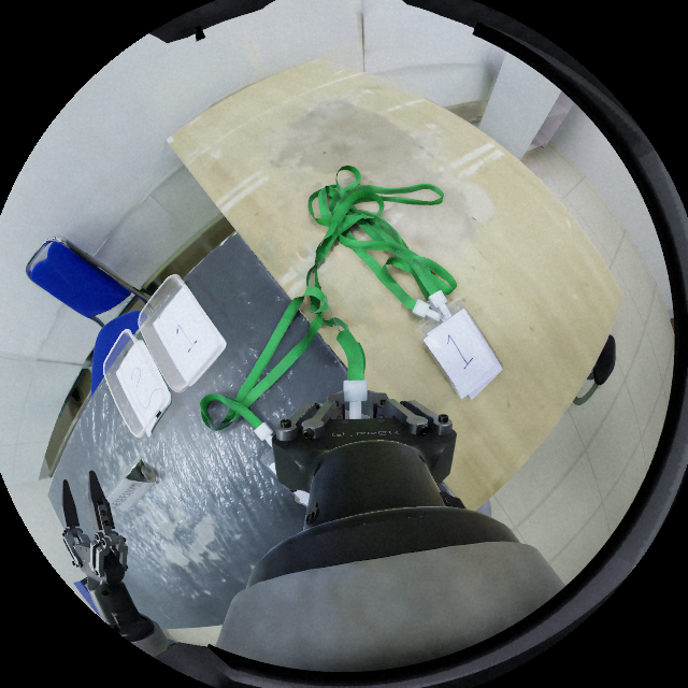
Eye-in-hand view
The clear plastic tray at pixel (139, 401) is at a depth of 35 cm.
Between the point at (347, 350) and the point at (553, 373), the nearer to the camera turns out to be the point at (347, 350).
The point at (175, 571) appears at a camera distance of 29 cm.
